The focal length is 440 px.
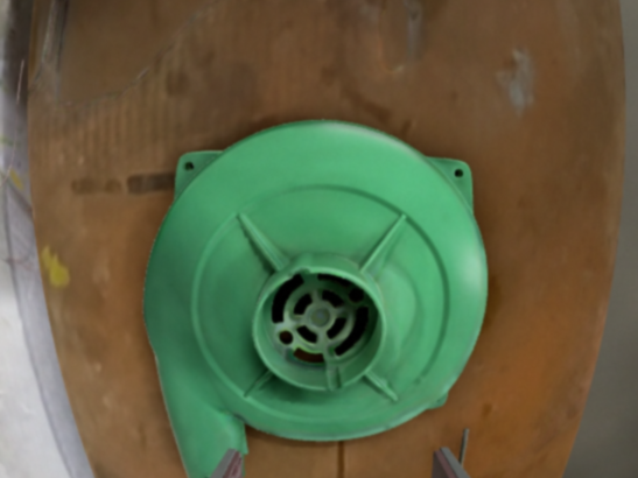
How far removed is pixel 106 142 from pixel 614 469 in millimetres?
1719

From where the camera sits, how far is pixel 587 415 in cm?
108.6

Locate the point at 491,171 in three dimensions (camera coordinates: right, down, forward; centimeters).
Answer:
(8.8, -3.5, 20.8)

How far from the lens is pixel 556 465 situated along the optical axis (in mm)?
245

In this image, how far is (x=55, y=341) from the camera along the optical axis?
241mm

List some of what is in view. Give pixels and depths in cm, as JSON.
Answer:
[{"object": "green plastic top cover", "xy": [385, 218], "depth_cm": 19.5}]

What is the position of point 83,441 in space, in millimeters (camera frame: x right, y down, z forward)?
(-171, 143, 258)

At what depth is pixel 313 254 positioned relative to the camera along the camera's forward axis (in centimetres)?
19.9

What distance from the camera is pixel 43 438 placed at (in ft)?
1.007

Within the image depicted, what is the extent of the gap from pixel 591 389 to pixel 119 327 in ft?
4.291

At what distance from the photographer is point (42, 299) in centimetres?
33.2

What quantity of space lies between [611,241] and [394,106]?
14.7 cm

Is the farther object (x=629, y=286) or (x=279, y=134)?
(x=629, y=286)

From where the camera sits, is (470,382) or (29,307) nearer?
(470,382)

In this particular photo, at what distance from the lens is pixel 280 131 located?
19.3 cm

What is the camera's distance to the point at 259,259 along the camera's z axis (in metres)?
0.201

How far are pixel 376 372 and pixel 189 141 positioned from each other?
0.495ft

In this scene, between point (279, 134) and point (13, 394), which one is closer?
point (279, 134)
